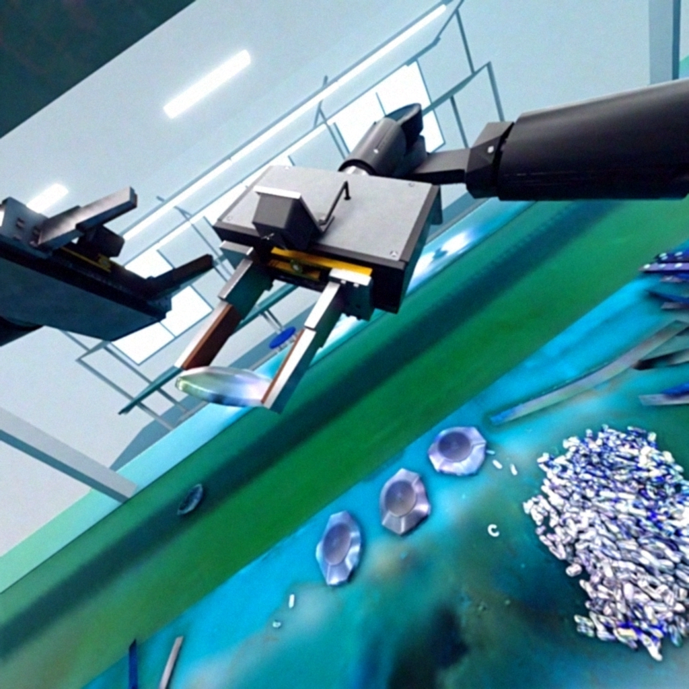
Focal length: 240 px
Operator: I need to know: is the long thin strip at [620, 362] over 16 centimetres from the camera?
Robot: Yes.
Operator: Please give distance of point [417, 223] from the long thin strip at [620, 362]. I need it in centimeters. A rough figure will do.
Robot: 24
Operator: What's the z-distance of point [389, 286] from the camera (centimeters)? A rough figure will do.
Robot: 15
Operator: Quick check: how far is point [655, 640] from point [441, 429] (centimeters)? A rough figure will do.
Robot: 17
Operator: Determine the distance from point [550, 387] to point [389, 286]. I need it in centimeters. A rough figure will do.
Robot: 22
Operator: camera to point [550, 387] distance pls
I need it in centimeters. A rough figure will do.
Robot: 24
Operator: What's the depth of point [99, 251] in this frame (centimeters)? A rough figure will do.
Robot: 24
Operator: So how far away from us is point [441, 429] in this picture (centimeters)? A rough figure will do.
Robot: 27
